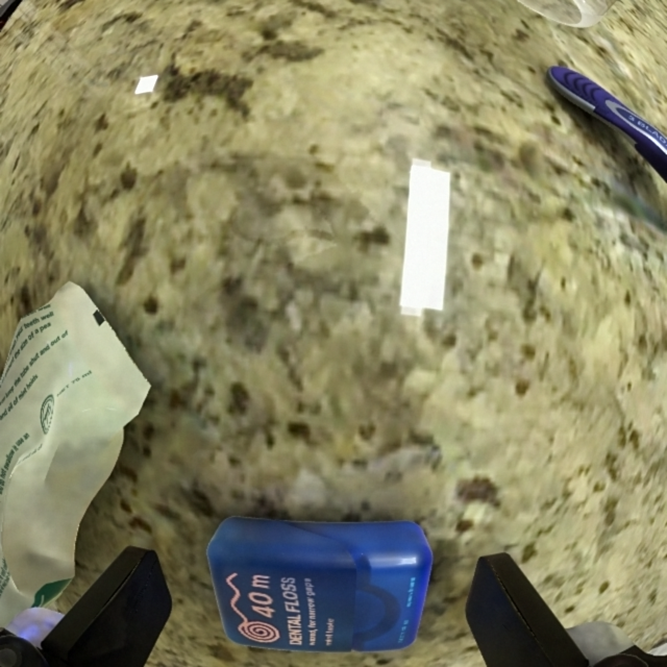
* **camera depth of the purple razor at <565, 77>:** 69 mm.
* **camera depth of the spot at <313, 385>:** 77 mm.
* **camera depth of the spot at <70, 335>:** 66 mm.
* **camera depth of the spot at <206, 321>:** 77 mm.
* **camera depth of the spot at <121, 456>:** 78 mm.
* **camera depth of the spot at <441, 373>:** 77 mm.
